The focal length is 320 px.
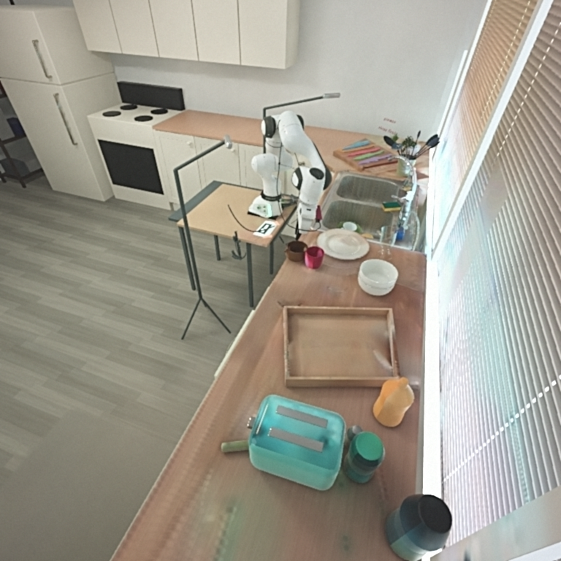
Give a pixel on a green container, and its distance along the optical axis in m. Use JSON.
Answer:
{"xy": [367, 459], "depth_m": 0.782}

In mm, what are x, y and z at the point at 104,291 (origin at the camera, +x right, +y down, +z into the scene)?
(-1454, 93, 2661)

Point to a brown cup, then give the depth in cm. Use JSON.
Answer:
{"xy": [299, 249], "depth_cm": 162.7}

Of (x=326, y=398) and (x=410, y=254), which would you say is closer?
(x=326, y=398)

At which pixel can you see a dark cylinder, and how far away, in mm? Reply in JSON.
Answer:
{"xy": [418, 536], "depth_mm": 658}

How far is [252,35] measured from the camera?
2.553 meters

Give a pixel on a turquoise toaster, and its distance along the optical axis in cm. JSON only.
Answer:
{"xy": [295, 434], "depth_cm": 80.1}

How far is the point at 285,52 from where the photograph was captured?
2.556m

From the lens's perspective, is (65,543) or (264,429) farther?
(65,543)

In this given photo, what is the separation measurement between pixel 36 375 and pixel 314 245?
1966 mm

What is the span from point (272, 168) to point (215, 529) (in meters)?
1.714

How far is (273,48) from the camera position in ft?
8.404

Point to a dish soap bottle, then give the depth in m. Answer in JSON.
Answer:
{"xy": [404, 214], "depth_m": 1.649}

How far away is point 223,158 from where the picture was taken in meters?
3.003

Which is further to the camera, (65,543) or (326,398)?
(65,543)

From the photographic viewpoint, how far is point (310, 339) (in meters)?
1.218

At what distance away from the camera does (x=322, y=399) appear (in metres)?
1.049

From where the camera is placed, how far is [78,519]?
1.531 metres

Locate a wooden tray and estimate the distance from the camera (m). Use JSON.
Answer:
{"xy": [364, 332], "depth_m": 1.249}

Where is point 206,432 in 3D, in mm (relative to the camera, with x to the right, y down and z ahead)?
(-221, 453, 964)

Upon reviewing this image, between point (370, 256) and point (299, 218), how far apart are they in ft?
1.387

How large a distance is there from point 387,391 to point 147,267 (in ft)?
8.258

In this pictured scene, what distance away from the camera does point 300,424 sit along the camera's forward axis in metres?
0.823
